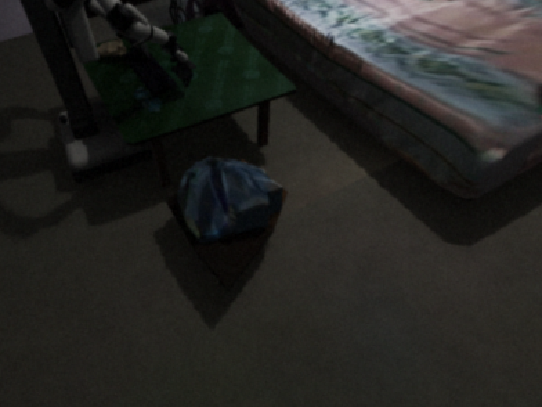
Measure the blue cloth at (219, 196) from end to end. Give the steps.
True span ≈ 40.7 cm
Opposite edges: (181, 208), (274, 181)
Span in pixels = √((274 - 181)² + (208 - 181)²) = 97 px
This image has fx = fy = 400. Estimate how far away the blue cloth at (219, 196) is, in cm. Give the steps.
Distance from the camera = focal length × true span / span in pixels = 400 × 40.7 / 97 = 167.8 cm
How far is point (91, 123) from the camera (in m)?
2.053
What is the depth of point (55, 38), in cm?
172.4
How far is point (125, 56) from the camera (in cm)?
216.8
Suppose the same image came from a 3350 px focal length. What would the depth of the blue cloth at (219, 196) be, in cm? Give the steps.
Distance from the camera = focal length × true span / span in pixels = 3350 × 40.7 / 97 = 1405.6 cm
